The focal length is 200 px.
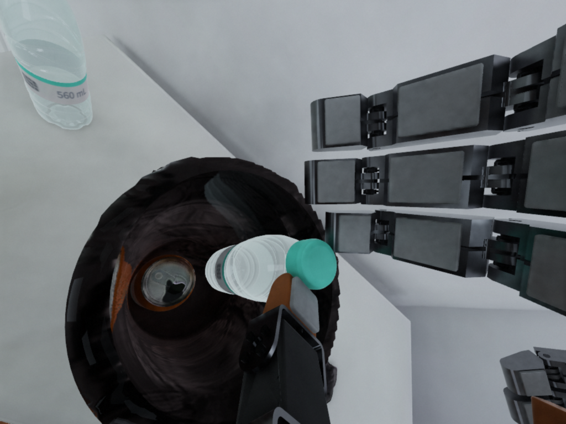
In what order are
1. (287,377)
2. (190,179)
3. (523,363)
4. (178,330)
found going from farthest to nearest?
(178,330)
(523,363)
(190,179)
(287,377)

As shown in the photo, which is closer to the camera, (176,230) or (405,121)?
(405,121)

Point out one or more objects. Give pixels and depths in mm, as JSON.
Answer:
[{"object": "clear bottle", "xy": [58, 44], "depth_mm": 213}, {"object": "orange can", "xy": [156, 285], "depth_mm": 227}]

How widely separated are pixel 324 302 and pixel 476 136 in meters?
0.171

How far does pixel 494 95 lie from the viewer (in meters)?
0.093

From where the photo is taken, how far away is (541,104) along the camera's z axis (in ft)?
0.266

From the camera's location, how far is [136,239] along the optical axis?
150 mm

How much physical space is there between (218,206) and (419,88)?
0.207m

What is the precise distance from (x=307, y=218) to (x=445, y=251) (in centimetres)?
12.5

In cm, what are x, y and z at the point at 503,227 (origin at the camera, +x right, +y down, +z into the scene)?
(10.8, 0.8, 9.8)

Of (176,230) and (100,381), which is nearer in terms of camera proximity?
(100,381)

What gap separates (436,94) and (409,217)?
0.067 metres

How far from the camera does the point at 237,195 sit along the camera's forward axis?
0.712 feet

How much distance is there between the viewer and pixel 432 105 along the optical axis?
99mm

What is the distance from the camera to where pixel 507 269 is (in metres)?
0.100

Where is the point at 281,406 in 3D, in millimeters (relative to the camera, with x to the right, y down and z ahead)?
(0, 59, 61)

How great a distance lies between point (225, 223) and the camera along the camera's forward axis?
283 mm

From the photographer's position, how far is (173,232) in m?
0.278
